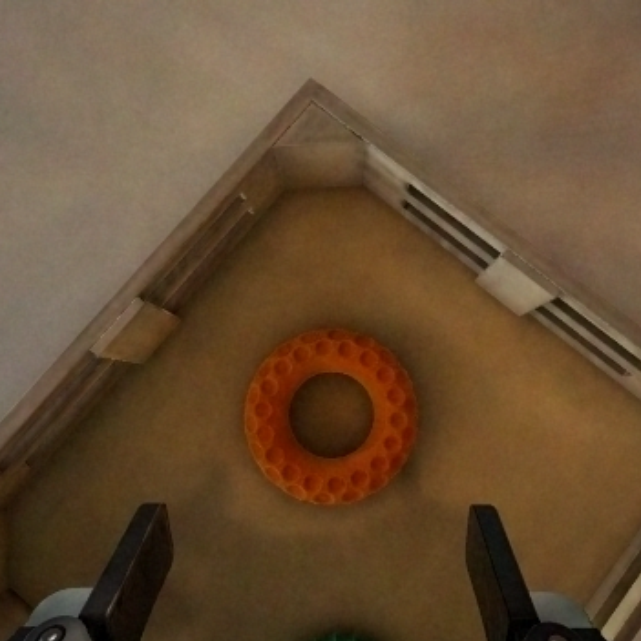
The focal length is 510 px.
Can you see if the point at (214, 110) is left of the fingertips?
=> Yes.
Can you see if the point at (504, 510) is left of the fingertips?
=> No.
Report the distance the orange ring located at (335, 477) lies ahead of the fingertips along the gripper's heading. Roughly is fine.
=> Roughly 7 centimeters.
Determine the axial distance between the fingertips and the point at (214, 110). Roughly is fine.
=> Roughly 20 centimeters.
Forward distance along the tool axis, fingertips to the point at (504, 510)? Roughly is fine.
=> Roughly 8 centimeters.
